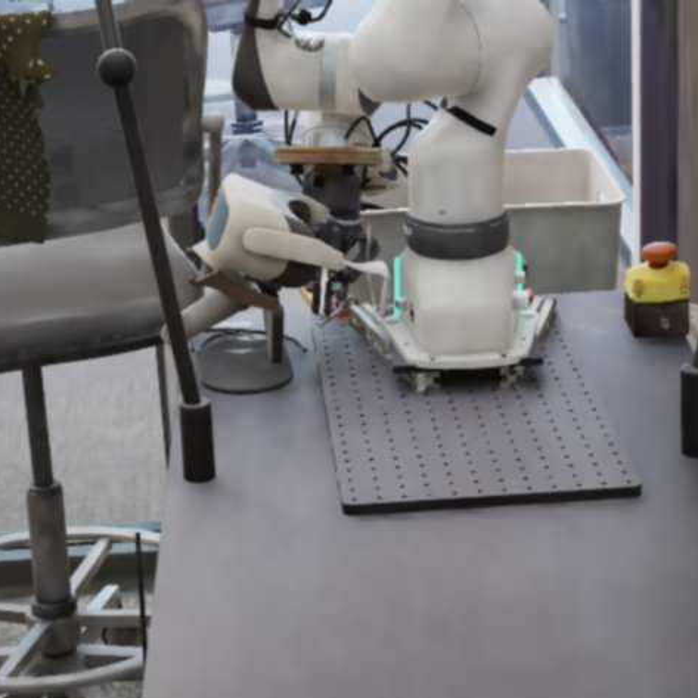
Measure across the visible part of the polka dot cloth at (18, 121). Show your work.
True span ≈ 27.8 cm
Endpoints: (11, 13), (26, 240)
Apparent span = √((26 - 11)² + (240 - 13)²) = 227 px
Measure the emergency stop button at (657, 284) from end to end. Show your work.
True span ≈ 11.4 cm
Endpoints: (657, 242), (657, 336)
Apparent span = 336 - 242 = 94 px
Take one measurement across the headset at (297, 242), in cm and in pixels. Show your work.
True span ≈ 22.3 cm
Endpoints: (209, 214), (388, 271)
Apparent span = √((388 - 209)² + (271 - 214)²) = 188 px
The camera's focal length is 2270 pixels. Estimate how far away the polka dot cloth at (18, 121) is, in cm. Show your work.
Depth = focal length × true span / apparent span = 2270 × 27.8 / 227 = 278.0 cm
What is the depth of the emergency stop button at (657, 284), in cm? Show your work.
Depth = focal length × true span / apparent span = 2270 × 11.4 / 94 = 275.3 cm
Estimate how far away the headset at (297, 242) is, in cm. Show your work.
Depth = focal length × true span / apparent span = 2270 × 22.3 / 188 = 269.3 cm
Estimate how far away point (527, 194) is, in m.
3.260
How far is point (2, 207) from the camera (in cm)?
276.7
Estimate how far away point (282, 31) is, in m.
2.574
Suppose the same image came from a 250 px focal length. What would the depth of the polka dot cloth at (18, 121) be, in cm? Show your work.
Depth = focal length × true span / apparent span = 250 × 27.8 / 227 = 30.6 cm
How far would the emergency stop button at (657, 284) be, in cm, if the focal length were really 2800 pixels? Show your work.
Depth = focal length × true span / apparent span = 2800 × 11.4 / 94 = 339.6 cm
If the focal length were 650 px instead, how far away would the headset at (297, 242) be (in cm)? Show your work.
Depth = focal length × true span / apparent span = 650 × 22.3 / 188 = 77.1 cm
